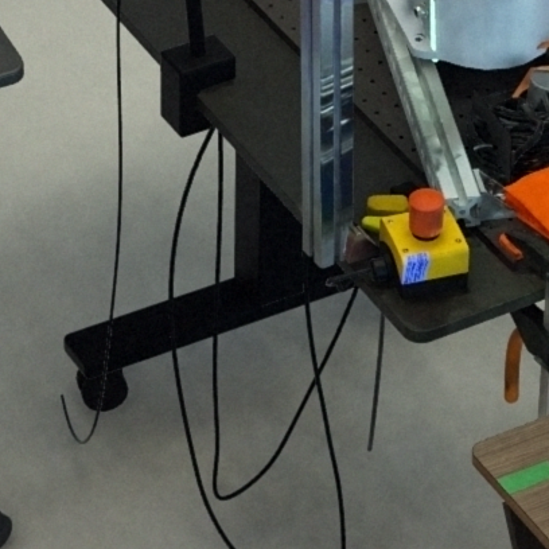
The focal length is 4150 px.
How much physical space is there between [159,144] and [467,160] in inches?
53.11

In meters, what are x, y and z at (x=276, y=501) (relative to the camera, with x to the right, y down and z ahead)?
(0.002, 0.280, 5.124)

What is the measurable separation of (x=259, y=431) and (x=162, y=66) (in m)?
0.806

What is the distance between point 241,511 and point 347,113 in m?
1.023

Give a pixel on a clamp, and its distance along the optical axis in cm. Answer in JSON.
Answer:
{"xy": [533, 248], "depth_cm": 426.1}

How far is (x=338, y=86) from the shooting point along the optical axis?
13.736ft

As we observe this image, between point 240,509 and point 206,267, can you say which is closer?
point 240,509

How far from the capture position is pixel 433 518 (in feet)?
16.715

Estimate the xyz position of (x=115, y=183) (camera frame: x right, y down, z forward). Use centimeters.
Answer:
(-21.5, -12.2, 559.8)

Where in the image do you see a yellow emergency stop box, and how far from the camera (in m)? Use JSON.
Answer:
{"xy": [437, 265], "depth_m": 4.244}

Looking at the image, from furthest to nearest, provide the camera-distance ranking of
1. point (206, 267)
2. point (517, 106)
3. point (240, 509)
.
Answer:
point (206, 267) → point (240, 509) → point (517, 106)

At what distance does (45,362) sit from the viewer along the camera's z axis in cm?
532.7

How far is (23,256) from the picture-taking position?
18.003ft

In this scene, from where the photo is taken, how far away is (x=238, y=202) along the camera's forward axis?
5.208 meters

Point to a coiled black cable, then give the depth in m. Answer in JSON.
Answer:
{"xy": [537, 120], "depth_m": 4.374}

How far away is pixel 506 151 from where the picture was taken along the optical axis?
435.7cm

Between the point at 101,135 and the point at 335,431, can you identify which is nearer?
the point at 335,431

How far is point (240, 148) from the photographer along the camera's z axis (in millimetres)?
4470

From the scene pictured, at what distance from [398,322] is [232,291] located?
104.7 cm

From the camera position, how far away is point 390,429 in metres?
5.218
